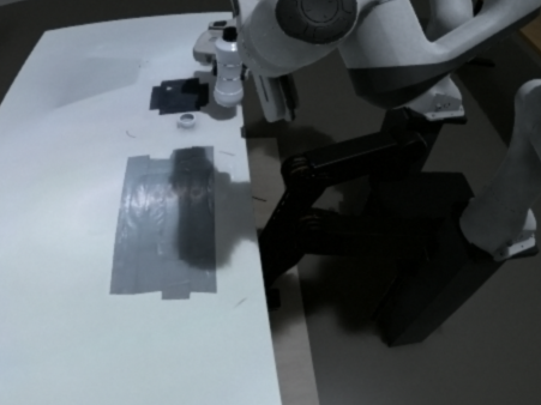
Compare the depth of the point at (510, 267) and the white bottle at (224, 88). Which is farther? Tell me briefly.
The point at (510, 267) sits farther back.
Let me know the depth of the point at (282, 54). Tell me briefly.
Estimated at 14.0 inches.
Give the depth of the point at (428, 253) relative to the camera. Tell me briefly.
About 40.1 inches.
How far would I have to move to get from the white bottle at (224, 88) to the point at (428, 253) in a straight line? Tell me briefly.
~26.8 inches
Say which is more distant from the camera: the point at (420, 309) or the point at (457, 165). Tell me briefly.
It would be the point at (457, 165).
